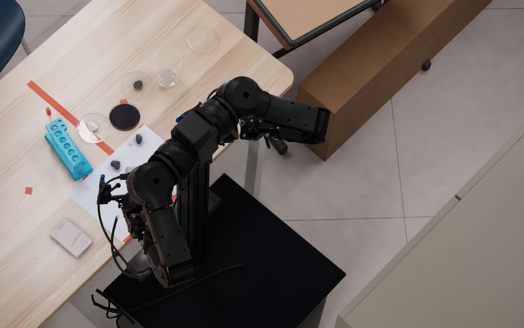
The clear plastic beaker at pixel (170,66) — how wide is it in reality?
It measures about 0.2 feet.

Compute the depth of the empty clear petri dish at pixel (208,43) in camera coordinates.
It's about 14.1 feet away.

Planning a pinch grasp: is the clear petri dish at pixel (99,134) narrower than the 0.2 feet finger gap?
No

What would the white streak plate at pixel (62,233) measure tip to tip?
Around 0.3 feet, longest side.

